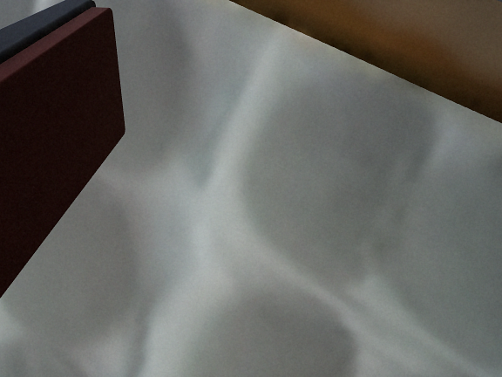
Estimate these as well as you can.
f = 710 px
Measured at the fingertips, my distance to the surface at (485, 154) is 5.7 cm.
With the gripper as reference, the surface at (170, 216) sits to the left.
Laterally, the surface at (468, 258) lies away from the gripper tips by 3.3 cm right.
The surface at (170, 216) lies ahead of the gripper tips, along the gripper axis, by 5.1 cm.
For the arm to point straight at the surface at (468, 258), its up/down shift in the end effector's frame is 5.5 cm down.
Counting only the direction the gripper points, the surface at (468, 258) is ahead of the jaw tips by 2.8 cm.
